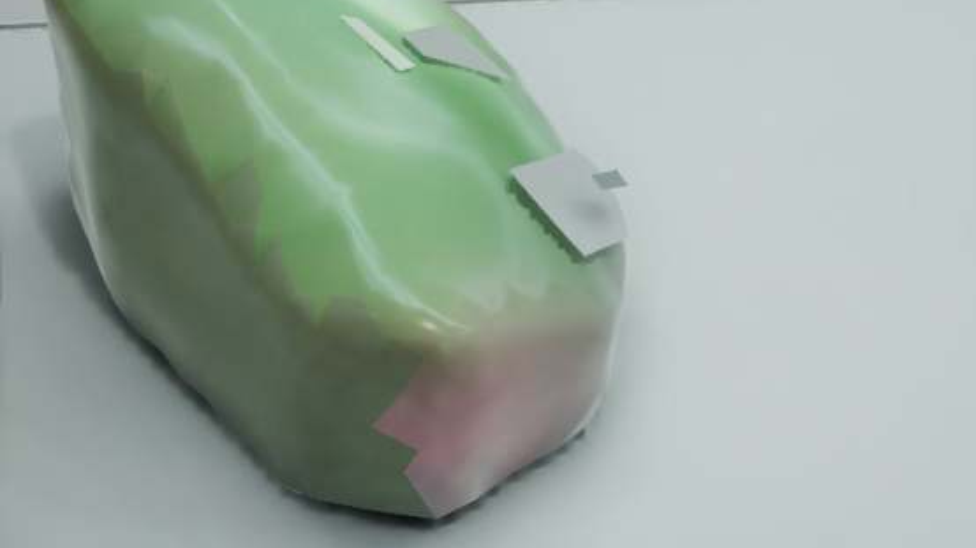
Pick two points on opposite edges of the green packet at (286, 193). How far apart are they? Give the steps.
Real size ≈ 9.8 cm
Opposite edges: (139, 333), (468, 22)
Size in the image = sqrt((468 - 139)^2 + (333 - 22)^2) = 453 px
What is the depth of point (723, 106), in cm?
68.8
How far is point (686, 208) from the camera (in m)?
0.66
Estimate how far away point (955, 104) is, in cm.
69.1
